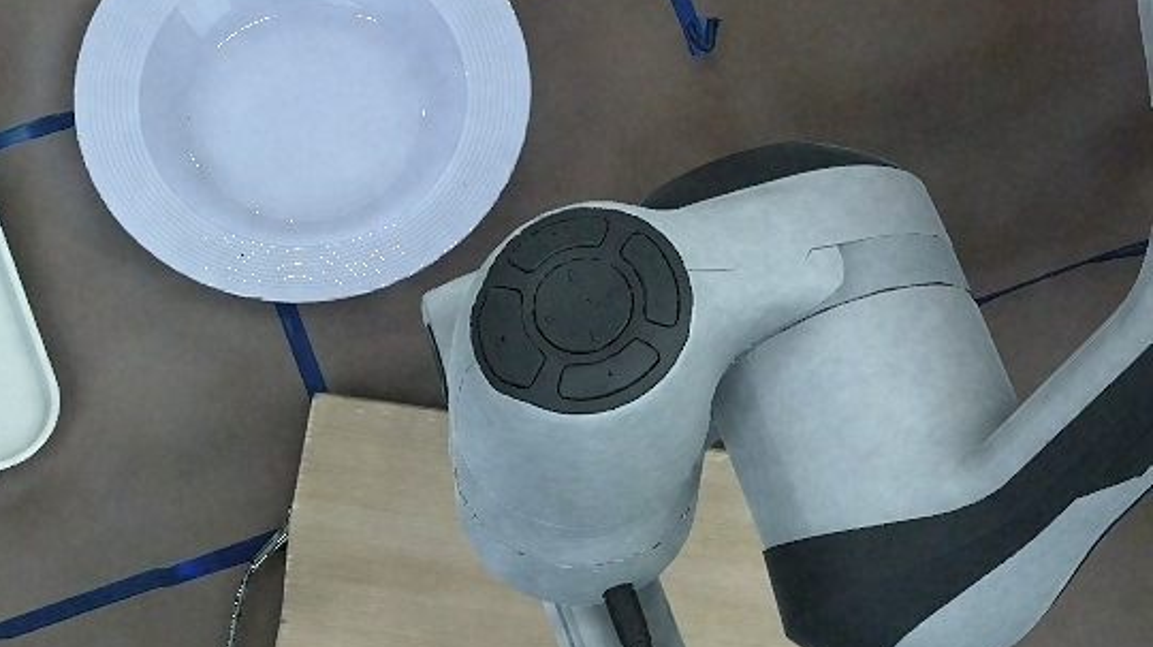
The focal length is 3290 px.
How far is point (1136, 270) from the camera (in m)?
1.591
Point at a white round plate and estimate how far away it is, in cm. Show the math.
Location: (210, 133)
Opposite edges: (75, 95), (531, 95)
Span in the image = 531 − 75 = 456 px
Real span ≈ 22.0 cm
Depth = focal length × real span ÷ span in the image = 3290 × 22.0 ÷ 456 = 158.7 cm
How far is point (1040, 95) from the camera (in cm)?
162.1
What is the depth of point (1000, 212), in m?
1.602
